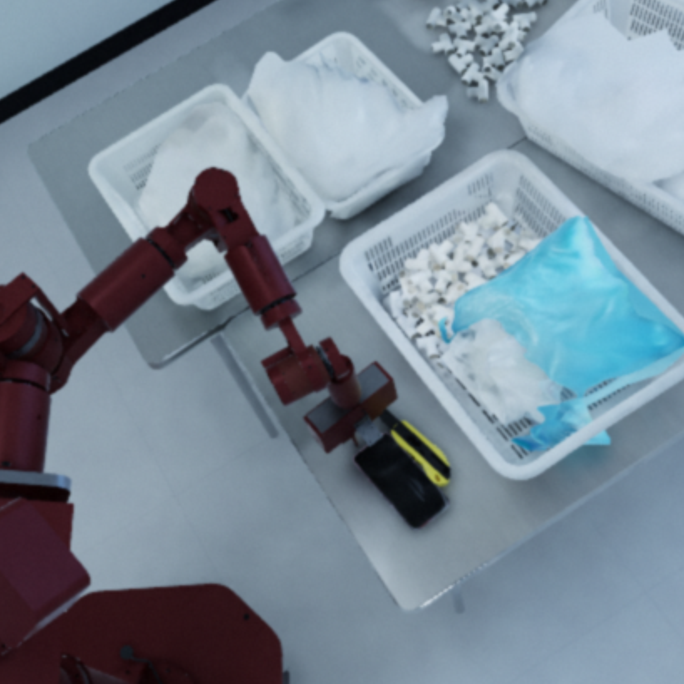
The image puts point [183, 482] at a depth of 2.4 meters.
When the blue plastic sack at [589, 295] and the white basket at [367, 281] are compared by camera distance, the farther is the white basket.
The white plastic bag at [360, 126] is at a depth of 1.7 meters.
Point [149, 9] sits 3.1 meters from the camera.
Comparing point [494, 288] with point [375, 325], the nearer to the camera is point [494, 288].
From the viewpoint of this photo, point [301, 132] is 1.7 meters away.
